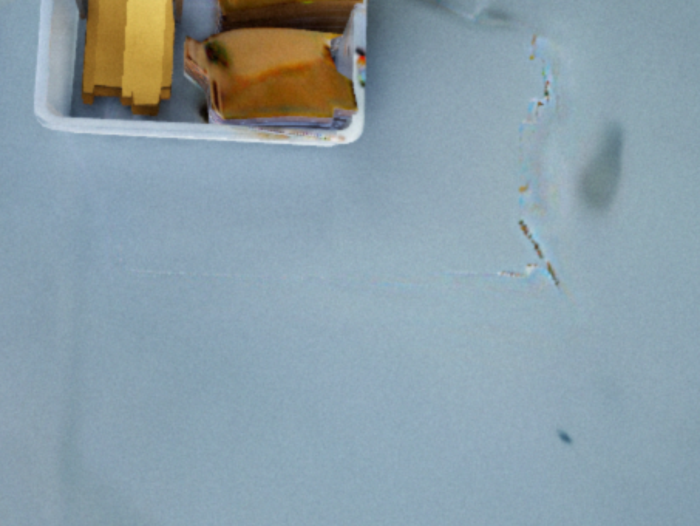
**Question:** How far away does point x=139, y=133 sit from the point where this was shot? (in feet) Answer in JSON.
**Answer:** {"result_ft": 9.2}

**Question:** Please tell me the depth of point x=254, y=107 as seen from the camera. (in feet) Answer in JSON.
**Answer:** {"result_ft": 9.2}

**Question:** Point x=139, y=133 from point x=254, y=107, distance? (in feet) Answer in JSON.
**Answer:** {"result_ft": 0.4}

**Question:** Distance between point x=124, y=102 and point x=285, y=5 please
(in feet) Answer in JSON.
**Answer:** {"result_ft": 0.6}

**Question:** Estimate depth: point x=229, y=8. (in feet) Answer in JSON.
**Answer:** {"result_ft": 9.3}

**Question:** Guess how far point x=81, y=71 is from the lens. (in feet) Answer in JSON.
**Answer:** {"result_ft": 9.5}

